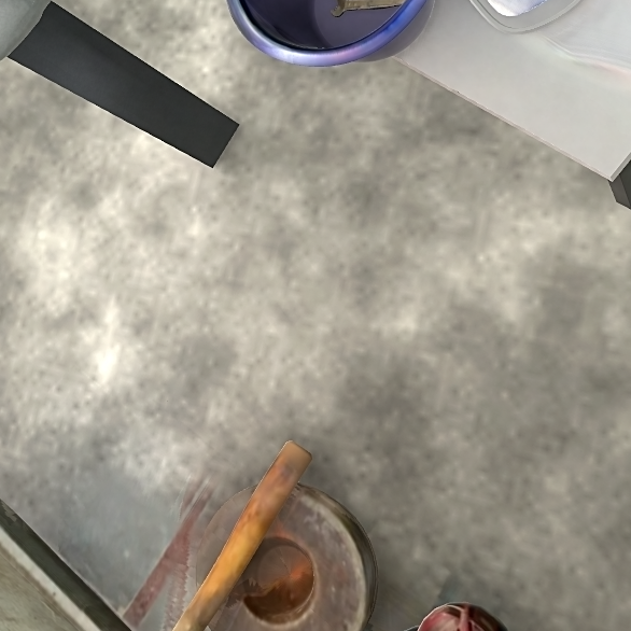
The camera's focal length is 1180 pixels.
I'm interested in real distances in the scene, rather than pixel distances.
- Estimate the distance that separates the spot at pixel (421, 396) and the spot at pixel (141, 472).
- 0.72 m
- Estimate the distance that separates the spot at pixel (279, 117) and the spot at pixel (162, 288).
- 0.52 m
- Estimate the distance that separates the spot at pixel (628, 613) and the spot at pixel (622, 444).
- 0.33 m
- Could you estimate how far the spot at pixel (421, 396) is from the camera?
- 2.73 m
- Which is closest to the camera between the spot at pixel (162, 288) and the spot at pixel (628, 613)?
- The spot at pixel (628, 613)
